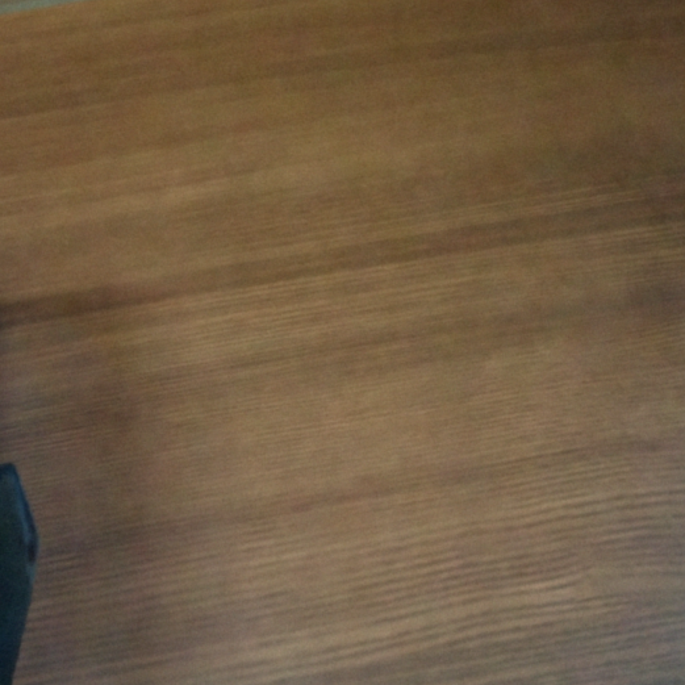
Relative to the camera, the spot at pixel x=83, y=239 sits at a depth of 358 mm.
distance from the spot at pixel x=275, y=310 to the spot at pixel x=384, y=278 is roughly 46 mm
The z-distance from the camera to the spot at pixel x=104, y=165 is 383 mm.
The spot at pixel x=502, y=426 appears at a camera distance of 287 mm.
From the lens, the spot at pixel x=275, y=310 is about 326 mm away.
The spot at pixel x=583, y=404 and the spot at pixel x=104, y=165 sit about 245 mm from each other.
